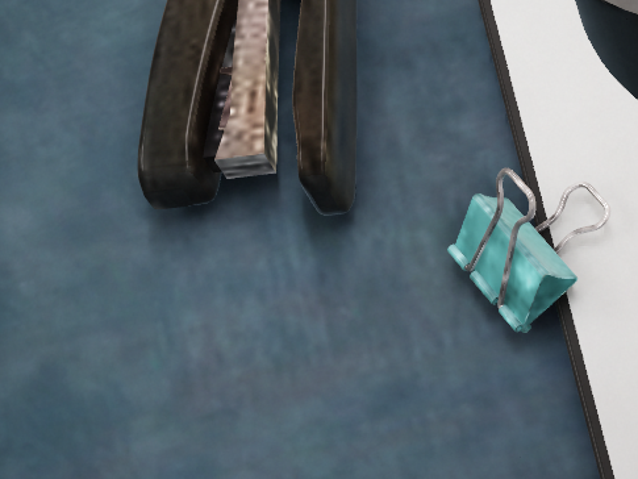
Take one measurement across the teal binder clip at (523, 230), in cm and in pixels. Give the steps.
Real span ~ 3.3 cm
Opposite edges: (489, 196), (576, 281)
Span in the image = sqrt((576 - 489)**2 + (281 - 196)**2) = 122 px
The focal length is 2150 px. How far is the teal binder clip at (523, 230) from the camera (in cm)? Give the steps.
Distance from the camera = focal length * real span / span in the image = 2150 * 3.3 / 122 = 58.2 cm
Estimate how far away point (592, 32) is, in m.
0.351
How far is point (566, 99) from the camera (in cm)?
57.8
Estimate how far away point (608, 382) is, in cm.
53.6
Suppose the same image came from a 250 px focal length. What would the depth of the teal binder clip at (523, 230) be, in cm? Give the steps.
Distance from the camera = focal length * real span / span in the image = 250 * 3.3 / 122 = 6.8 cm
